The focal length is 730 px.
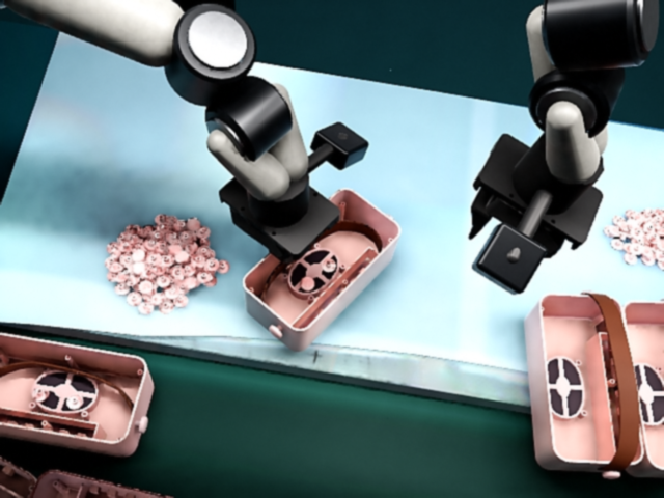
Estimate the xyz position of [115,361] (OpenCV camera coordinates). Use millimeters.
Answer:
(-216, 112, 725)

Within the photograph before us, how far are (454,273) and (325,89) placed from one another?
1.007 ft

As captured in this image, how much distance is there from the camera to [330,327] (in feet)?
2.561

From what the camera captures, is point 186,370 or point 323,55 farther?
point 323,55

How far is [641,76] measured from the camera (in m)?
2.058

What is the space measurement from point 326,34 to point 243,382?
4.866 feet

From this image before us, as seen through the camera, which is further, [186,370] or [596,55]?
[186,370]

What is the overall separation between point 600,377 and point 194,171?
0.509 meters

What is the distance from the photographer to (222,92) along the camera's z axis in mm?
568

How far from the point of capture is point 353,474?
2.390ft

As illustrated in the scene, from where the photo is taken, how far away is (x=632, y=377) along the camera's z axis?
0.682 m

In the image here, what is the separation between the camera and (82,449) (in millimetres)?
713

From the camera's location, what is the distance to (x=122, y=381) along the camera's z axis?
2.474 ft

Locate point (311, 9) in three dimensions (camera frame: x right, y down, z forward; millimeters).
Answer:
(-58, -690, 2094)

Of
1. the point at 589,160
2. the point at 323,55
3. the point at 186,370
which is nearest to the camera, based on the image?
the point at 589,160

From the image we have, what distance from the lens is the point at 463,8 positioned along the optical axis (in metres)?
2.145

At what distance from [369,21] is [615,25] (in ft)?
5.640

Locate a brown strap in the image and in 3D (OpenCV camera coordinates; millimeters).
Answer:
(620, 346), at (278, 93, 698)
